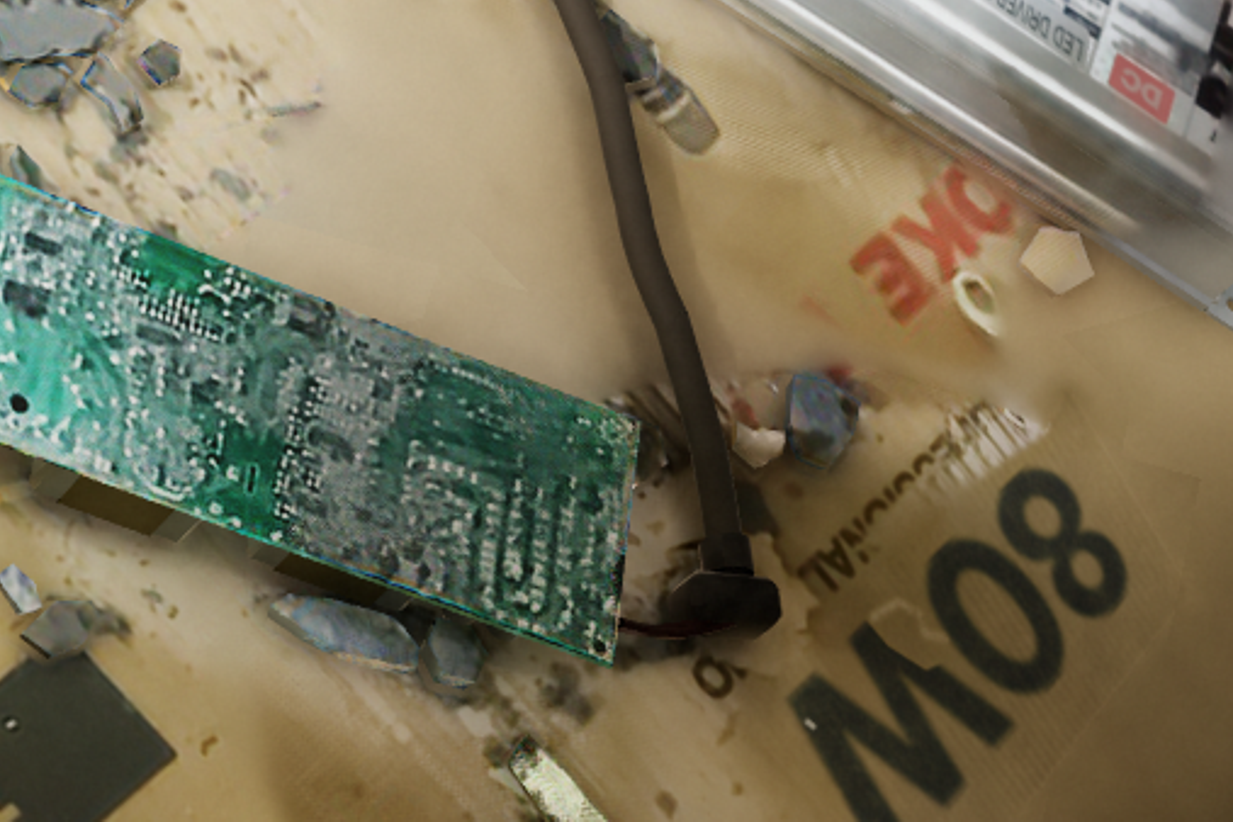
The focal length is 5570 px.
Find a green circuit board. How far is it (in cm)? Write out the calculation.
Pixel: (516, 480)
Endpoints: (173, 542), (274, 280)
Apparent size = sqrt((274 - 173)^2 + (542 - 280)^2) = 281 px
Actual size: about 6.8 cm
Depth = focal length * actual size / apparent size = 5570 * 6.8 / 281 = 134.8 cm
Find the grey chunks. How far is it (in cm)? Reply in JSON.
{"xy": [42, 20], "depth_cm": 136.8}
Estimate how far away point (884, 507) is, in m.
1.43
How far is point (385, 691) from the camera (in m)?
1.33
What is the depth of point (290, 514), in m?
1.30
